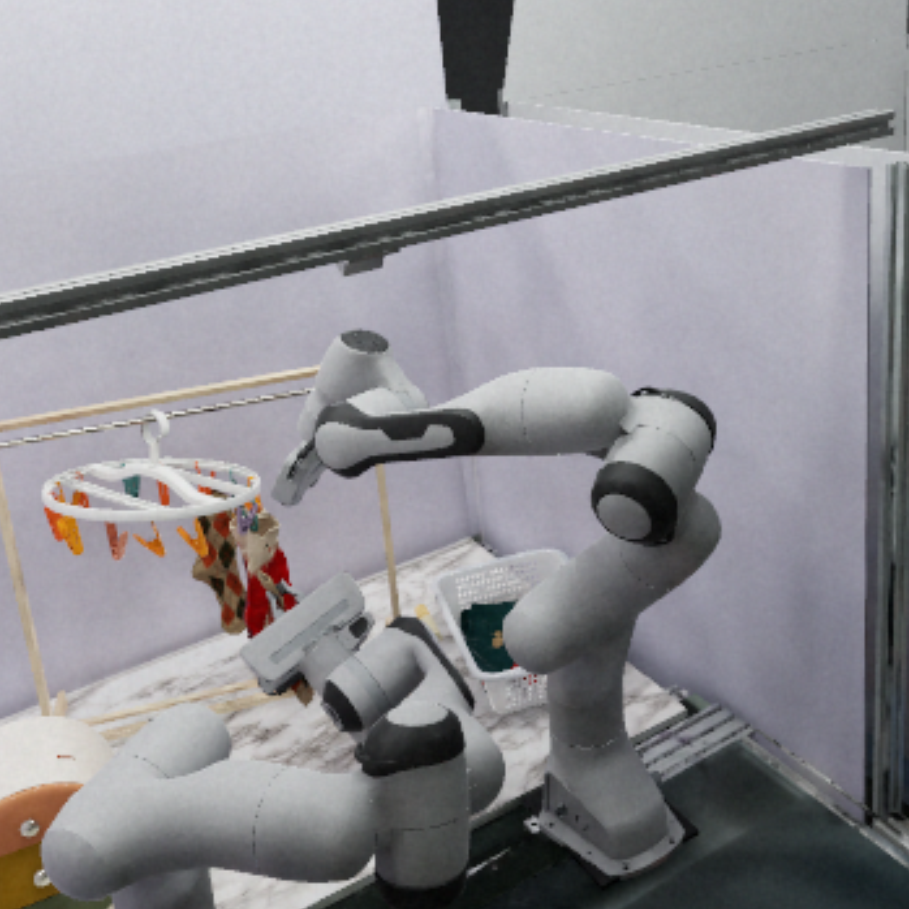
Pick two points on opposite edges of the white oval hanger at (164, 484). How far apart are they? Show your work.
Real span ≈ 33.0 cm
Edge pixels: (44, 488), (260, 481)
Span in pixels = √((260 − 44)² + (488 − 481)²) = 216 px
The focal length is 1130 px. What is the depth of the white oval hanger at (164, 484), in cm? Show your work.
Depth = focal length × real span ÷ span in pixels = 1130 × 33.0 ÷ 216 = 172.6 cm
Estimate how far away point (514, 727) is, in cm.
185.8
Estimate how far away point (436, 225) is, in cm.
106.5
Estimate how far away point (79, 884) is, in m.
1.173
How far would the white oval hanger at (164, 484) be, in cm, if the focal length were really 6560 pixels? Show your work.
Depth = focal length × real span ÷ span in pixels = 6560 × 33.0 ÷ 216 = 1002.2 cm
